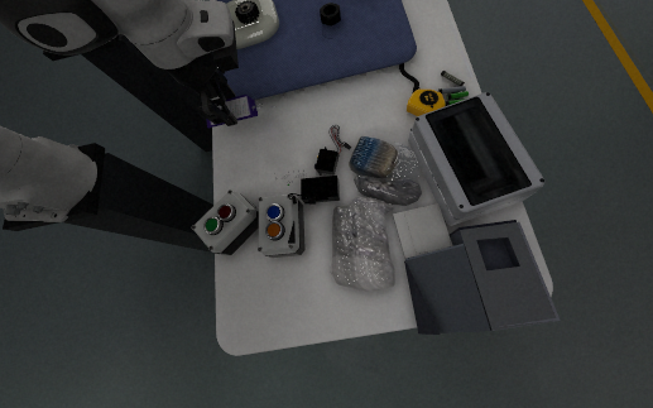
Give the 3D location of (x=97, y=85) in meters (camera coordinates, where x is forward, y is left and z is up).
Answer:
(1.737, 1.356, 0.712)

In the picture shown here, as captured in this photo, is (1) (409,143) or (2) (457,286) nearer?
(2) (457,286)

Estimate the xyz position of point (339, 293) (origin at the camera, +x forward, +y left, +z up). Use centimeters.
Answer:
(52.4, -2.3, -15.4)

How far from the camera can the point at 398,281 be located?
513mm

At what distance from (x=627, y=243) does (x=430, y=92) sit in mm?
1121

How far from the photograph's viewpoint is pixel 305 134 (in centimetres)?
61.6

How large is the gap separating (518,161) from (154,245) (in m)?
1.473

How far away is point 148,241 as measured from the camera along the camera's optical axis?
1412mm

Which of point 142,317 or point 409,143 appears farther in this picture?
point 142,317

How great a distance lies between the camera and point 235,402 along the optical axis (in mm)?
1176

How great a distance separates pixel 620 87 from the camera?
1234 millimetres

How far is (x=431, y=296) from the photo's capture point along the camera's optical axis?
47.4cm

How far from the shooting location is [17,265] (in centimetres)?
149.4

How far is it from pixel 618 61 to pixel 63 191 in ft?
6.820

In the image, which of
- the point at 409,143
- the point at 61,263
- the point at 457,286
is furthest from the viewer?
the point at 61,263

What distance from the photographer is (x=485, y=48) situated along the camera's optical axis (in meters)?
1.389

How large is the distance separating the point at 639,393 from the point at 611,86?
119.2 cm
